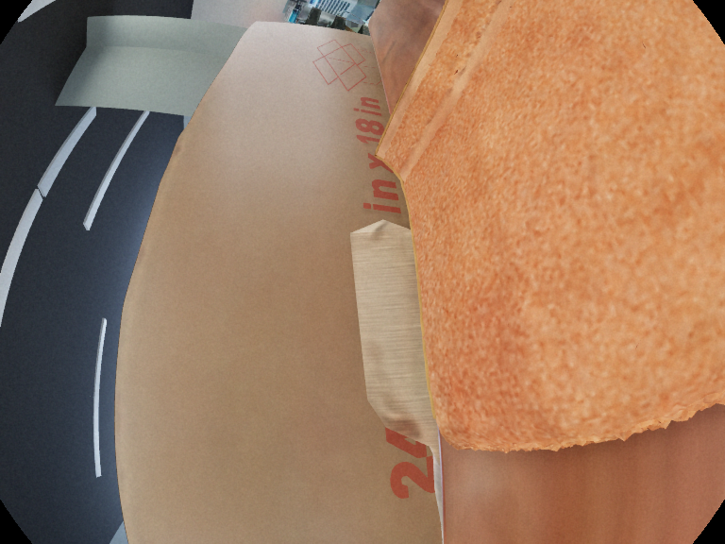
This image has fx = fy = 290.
Q: Find the distance between the point at (555, 526) and the camera. Answer in inches.
A: Around 2.4 inches
Q: Is the point at (455, 255) out past 2 inches from the camera? (yes/no)
A: Yes
Q: Depth reading at the point at (274, 453)? Answer in inches.
A: Around 4.7 inches
Q: Distance of the point at (370, 361) from the lens? Answer in inches.
A: Around 6.0 inches
Q: Where along the depth axis is the point at (443, 289), counting from the camera? Answer in inches.
A: Around 4.2 inches
Q: I need to know: is the point at (181, 477) over 9 inches from the camera? (yes/no)
A: No
Q: What distance separates the point at (268, 497) from the camera? Answer in inches.
A: Around 4.3 inches
